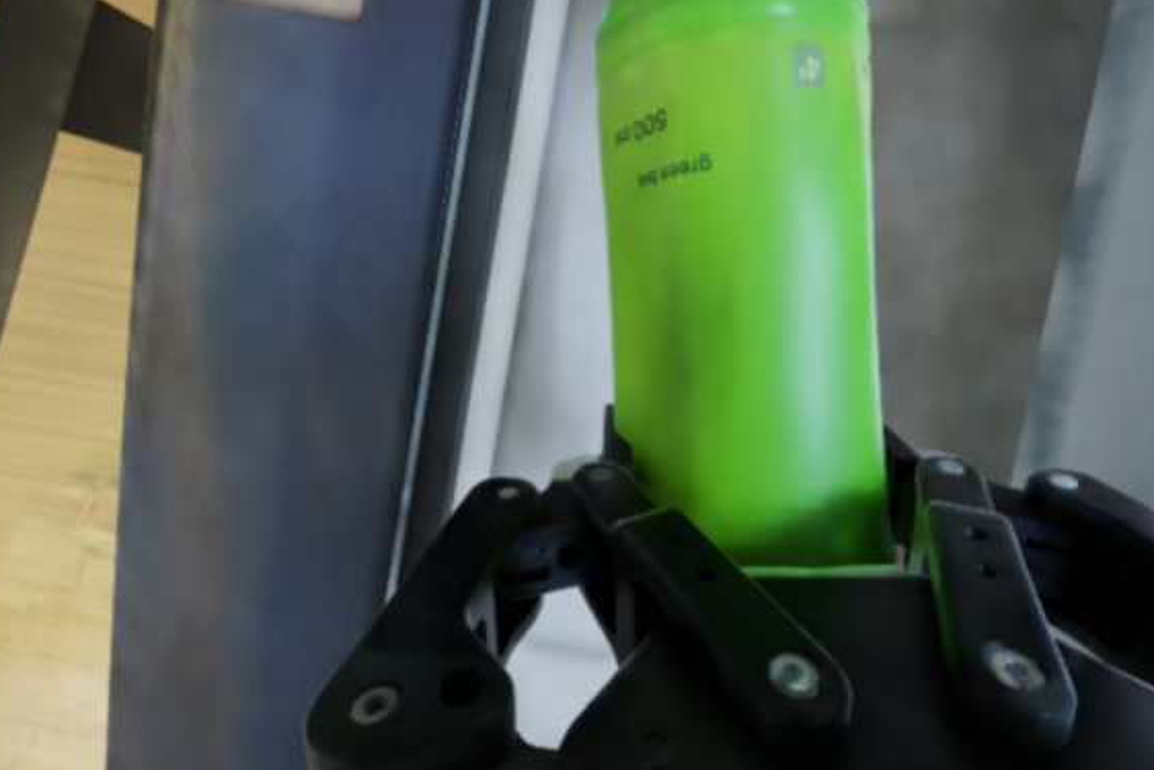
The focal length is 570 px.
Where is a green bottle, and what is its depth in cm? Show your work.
Location: (771, 368)
Opposite edges: (608, 255), (872, 241)
Size in pixels = sqrt((872 - 608)^2 + (255 - 241)^2) = 264 px
Physical size: about 5.7 cm
Distance = focal length * physical size / size in pixels = 570 * 5.7 / 264 = 12.3 cm
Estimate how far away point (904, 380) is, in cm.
35.9
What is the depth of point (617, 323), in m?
0.139
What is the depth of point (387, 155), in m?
0.187
